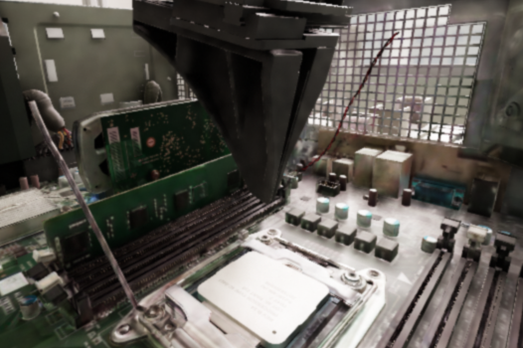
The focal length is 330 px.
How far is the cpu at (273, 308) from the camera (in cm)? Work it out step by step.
Actual size ~ 4.3 cm
Endpoints: (225, 266), (302, 334)
Apparent size = sqrt((302 - 225)**2 + (334 - 266)**2) = 103 px
Depth = focal length * actual size / apparent size = 330 * 4.3 / 103 = 13.8 cm
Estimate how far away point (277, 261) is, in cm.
15.1
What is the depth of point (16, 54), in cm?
26.0
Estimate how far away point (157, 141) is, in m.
0.227
